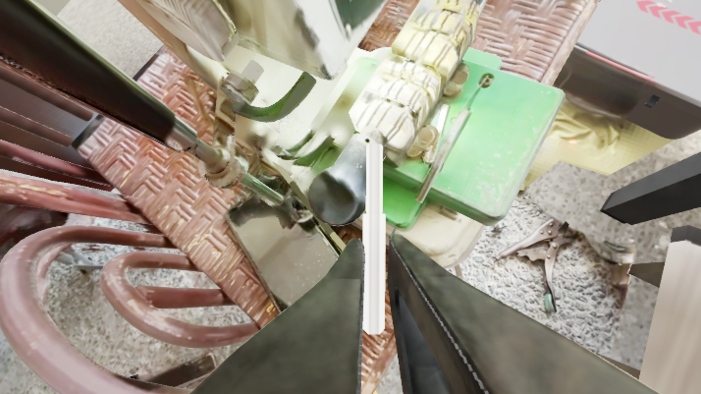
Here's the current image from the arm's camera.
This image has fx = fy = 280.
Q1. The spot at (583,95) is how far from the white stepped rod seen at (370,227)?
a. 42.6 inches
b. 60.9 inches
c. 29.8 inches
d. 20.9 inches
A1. c.

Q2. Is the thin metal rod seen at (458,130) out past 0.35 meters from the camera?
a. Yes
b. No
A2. b.

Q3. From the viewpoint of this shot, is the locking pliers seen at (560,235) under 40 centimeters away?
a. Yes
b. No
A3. b.

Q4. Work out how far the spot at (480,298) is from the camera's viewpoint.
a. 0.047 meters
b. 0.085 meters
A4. a.

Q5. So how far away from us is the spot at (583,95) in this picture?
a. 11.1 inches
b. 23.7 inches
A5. b.

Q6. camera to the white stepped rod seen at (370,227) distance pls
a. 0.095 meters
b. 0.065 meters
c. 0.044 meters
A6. a.

